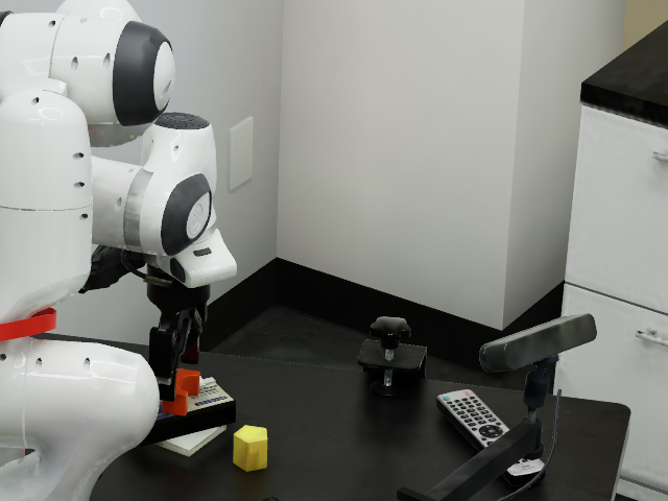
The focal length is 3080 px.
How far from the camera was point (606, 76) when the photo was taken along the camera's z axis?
4.920 metres

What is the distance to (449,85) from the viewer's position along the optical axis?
17.446ft

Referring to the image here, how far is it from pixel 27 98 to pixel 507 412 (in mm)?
974

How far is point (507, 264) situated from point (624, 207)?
494 mm

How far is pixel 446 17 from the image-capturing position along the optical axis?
207.33 inches

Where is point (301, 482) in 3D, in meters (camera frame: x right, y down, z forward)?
(-0.038, 0.271, 3.593)

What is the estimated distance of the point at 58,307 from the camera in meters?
5.082

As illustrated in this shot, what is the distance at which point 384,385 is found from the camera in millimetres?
3785

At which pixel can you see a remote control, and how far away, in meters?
(456, 411), 3.707 meters

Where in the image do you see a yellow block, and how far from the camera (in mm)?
[251, 454], 3601 mm

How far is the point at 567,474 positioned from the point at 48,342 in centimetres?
81.5

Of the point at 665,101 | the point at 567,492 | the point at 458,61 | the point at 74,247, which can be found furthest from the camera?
the point at 458,61

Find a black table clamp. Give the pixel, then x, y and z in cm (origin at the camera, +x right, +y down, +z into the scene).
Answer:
(380,360), at (5.7, 13.5, 376.7)

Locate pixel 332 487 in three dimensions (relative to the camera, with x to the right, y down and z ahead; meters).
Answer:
(-0.002, 0.276, 3.585)

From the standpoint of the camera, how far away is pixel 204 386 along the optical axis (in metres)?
3.704

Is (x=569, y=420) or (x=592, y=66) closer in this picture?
(x=569, y=420)

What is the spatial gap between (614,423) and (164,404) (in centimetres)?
55.0

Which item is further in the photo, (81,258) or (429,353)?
(429,353)

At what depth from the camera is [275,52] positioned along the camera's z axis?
17.929ft

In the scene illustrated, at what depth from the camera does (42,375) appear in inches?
119.12
